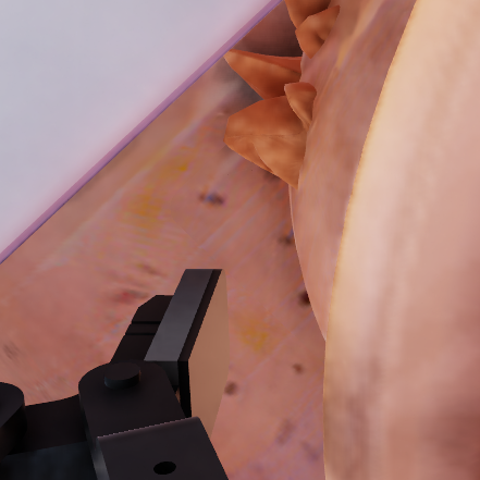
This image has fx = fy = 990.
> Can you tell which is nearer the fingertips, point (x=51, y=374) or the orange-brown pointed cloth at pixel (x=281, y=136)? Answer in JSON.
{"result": "orange-brown pointed cloth at pixel (x=281, y=136)"}
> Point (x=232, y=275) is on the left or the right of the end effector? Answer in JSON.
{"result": "left"}
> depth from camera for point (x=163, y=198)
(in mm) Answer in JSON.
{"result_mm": 279}
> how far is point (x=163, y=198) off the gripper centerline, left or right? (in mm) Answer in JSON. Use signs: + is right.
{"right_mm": -58}
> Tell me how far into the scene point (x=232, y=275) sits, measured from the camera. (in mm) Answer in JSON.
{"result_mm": 294}
